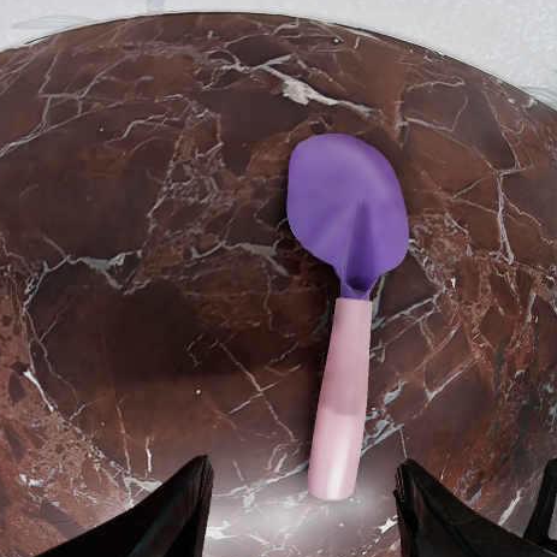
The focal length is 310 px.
Operator: How far are the surface at [149, 375] and the purple utensil @ [356, 225] from each other in centimetres?
Robot: 12.7
Operator: The purple utensil @ [356, 225] is how far from the camera in centimetres?
Robot: 14.6
Operator: What's the distance to the surface at [218, 531] from the camera position in centimetres?
Robot: 12.9
Operator: Okay, how far behind the surface at [428, 296] does the surface at [397, 99] sit in centimetres?
Robot: 2.6
Operator: How far is the surface at [149, 375] from me, looking through this camera in centimetres?
Robot: 14.1
Operator: does the surface at [37, 72] exceed 8.2 cm in distance from the camera
Robot: Yes.
Operator: How far does the surface at [420, 381] lie from the point of view of this shot in centimetres?
Robot: 16.3
Operator: how far the surface at [55, 35] from the surface at [37, 72]
(in centimetres)
Robot: 5.0
